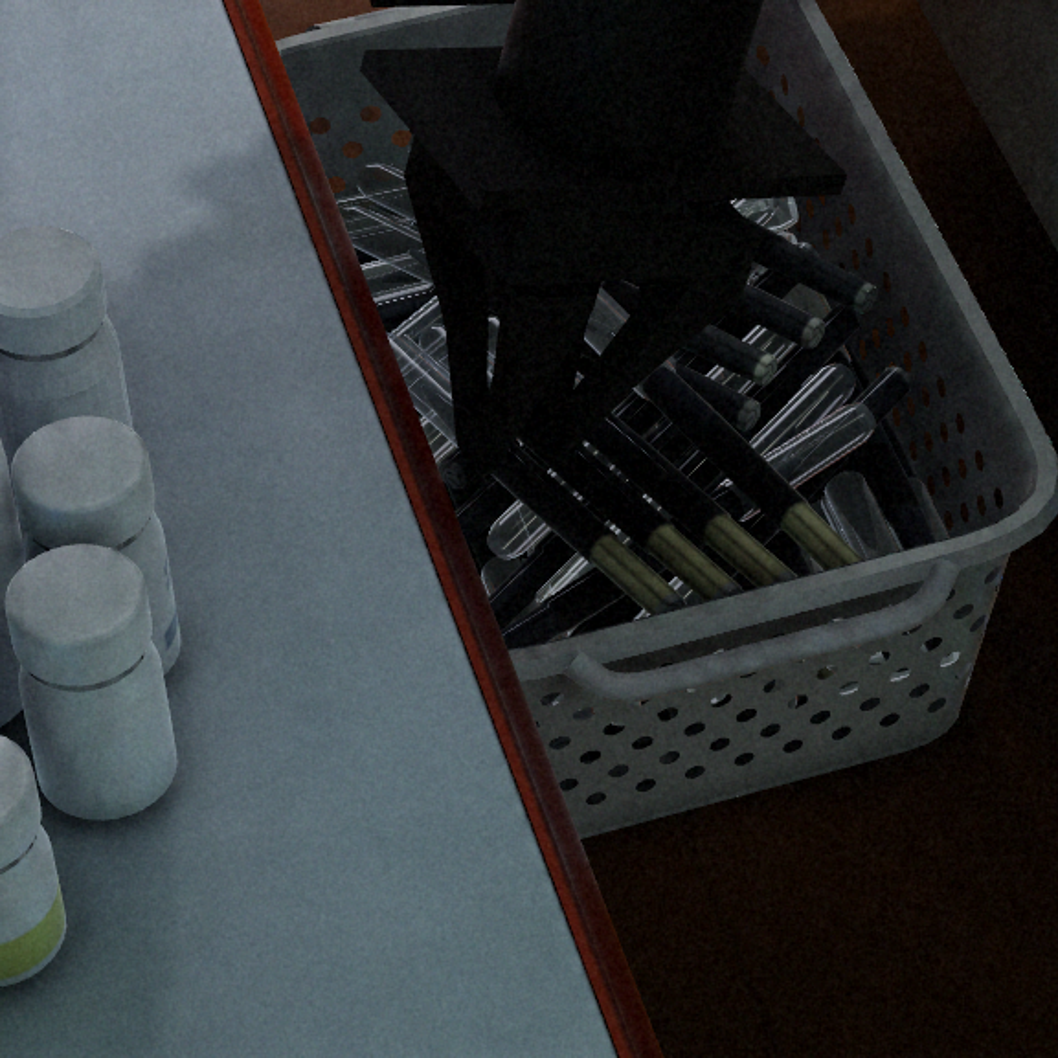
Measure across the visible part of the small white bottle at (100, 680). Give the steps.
True size ≈ 2.9 cm
Endpoints: (20, 694), (161, 670)
Apparent size = √((161 - 20)² + (694 - 670)²) = 143 px
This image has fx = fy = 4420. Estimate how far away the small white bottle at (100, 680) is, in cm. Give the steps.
Distance = focal length × true size / apparent size = 4420 × 2.9 / 143 = 89.6 cm
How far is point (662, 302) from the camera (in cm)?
108.3
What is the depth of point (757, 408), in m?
1.16
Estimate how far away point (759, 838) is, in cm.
115.5
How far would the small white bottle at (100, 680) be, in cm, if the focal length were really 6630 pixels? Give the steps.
Distance = focal length × true size / apparent size = 6630 × 2.9 / 143 = 134.5 cm
